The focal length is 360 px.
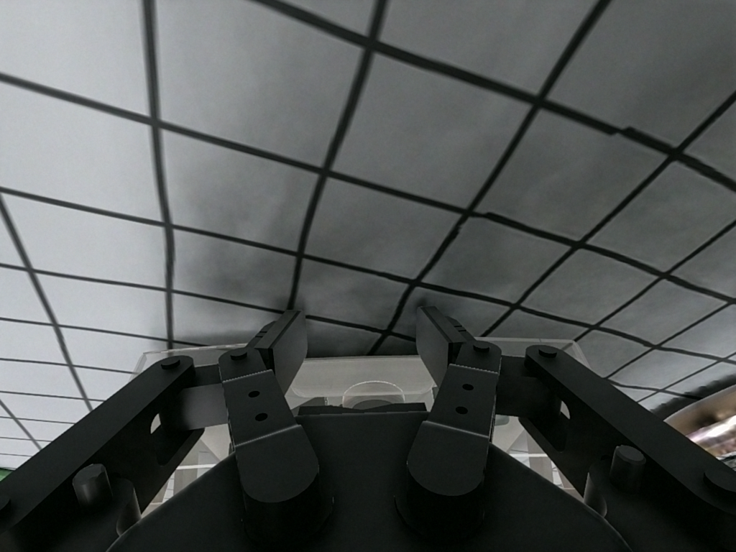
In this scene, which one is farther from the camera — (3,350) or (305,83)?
(3,350)

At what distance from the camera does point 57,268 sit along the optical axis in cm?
13.3

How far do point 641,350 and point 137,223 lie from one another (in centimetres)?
23.8

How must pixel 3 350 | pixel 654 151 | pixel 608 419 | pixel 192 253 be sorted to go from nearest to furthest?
pixel 608 419, pixel 654 151, pixel 192 253, pixel 3 350

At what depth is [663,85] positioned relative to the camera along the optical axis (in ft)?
0.307

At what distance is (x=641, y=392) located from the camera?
222 millimetres

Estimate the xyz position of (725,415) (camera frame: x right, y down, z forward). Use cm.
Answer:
(20.4, 8.0, 20.3)

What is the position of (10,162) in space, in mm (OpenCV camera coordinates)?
(-104, -33, 103)

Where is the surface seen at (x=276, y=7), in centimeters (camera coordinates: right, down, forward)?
(-2.0, -6.0, 7.9)

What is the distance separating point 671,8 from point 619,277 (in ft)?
0.314

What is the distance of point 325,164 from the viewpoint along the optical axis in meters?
0.106

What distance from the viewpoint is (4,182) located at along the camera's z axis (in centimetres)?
10.7

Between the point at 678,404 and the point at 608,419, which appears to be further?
the point at 678,404

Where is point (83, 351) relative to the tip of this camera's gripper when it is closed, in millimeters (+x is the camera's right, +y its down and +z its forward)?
(-135, 13, 19)

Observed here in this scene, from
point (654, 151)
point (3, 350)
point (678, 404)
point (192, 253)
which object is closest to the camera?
point (654, 151)

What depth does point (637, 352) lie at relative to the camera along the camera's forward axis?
18.8cm

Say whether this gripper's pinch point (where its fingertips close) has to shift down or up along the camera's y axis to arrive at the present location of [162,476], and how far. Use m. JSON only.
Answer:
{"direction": "down", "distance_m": 0.028}

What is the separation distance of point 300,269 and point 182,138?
0.191 ft

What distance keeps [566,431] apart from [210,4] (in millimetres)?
141

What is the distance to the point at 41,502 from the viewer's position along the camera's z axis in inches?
2.40

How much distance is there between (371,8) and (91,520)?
11.8 centimetres

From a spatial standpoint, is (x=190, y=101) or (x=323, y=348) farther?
(x=323, y=348)

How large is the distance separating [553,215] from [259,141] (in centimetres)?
9.9

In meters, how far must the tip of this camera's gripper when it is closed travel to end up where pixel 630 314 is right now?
0.125

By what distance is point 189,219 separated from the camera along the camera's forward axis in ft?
0.391

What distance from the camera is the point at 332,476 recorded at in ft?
0.217

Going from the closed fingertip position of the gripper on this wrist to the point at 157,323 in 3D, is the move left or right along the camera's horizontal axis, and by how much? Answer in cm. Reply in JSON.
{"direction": "left", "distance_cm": 9.1}
